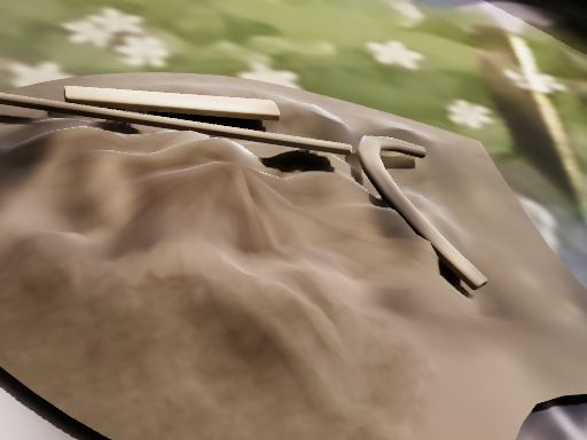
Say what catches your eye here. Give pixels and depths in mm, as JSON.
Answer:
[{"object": "thin brown stick", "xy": [60, 107], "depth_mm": 406}]

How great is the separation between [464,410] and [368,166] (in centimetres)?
9.4

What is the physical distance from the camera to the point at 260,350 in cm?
33.2

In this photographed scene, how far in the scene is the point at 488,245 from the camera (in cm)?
40.9

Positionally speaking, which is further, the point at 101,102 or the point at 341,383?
the point at 101,102

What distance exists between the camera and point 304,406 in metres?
0.326

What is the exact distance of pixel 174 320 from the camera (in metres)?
0.336

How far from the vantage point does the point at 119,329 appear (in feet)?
1.095

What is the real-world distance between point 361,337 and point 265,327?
0.028 m

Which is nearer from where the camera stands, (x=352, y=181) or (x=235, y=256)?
(x=235, y=256)

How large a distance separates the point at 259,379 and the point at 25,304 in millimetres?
62

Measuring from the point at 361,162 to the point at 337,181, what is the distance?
1.9 centimetres

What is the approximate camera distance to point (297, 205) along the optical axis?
1.270 feet

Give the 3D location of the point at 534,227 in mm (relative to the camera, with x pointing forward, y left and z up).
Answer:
(436, -80, -2)

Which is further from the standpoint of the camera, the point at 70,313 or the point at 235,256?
the point at 235,256

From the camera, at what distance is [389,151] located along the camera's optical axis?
0.443 meters

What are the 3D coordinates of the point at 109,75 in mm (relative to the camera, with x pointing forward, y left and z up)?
(455, 63, 50)

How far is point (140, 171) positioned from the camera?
0.381 metres
